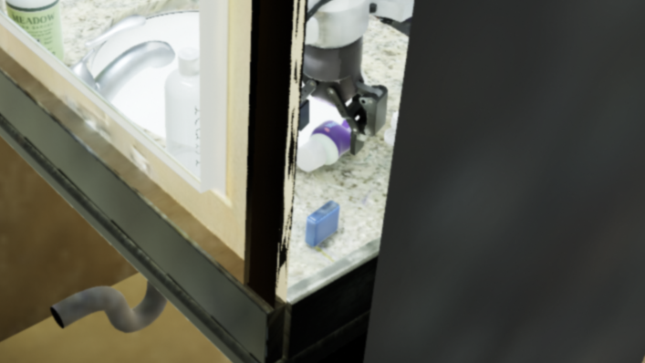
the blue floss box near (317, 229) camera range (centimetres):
110.2
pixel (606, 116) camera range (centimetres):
92.0
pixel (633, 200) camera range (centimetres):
108.0
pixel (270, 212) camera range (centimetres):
87.6
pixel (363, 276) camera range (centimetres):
100.7
